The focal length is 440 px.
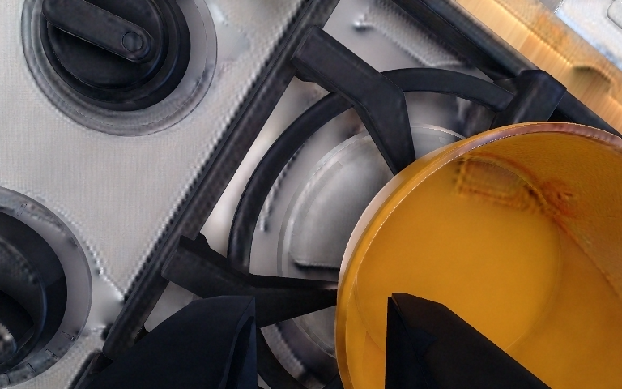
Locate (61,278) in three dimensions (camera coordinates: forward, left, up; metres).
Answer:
(0.121, 0.069, -0.023)

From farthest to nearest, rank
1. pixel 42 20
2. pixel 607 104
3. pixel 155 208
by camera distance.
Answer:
pixel 607 104, pixel 155 208, pixel 42 20

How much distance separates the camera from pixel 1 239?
109mm

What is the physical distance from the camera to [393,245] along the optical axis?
117 mm

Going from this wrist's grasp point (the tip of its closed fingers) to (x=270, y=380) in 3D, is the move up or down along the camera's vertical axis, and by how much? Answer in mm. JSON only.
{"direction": "down", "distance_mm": 24}

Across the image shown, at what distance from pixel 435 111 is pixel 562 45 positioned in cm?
5.8

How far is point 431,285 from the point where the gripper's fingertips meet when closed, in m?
0.05

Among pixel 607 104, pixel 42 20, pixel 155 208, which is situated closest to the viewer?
pixel 42 20

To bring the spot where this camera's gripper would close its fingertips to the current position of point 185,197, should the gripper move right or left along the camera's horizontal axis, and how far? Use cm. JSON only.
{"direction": "left", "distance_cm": 3.8}

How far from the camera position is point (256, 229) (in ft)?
0.43

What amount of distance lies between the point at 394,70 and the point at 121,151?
7.8cm

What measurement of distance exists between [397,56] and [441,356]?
9.7 cm

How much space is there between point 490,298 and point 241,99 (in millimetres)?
91

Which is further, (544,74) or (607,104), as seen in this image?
(607,104)

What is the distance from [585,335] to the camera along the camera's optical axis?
0.12m

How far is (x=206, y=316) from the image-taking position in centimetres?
6.7

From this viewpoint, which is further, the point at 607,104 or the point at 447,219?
the point at 607,104

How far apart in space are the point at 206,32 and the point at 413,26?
6.1 centimetres

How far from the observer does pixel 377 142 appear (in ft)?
0.39

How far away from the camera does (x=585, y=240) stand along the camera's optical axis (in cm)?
11.7

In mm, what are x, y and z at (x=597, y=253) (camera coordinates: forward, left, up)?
(116, -76, -16)

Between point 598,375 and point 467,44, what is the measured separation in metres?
0.10

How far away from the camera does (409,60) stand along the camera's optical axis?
0.13 metres

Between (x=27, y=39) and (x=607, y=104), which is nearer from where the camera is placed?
(x=27, y=39)

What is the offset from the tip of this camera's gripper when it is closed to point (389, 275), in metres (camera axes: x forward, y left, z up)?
(0.037, -0.020, 0.008)

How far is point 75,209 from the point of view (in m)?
0.12

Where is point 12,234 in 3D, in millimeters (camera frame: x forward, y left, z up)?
(112, 77, -10)
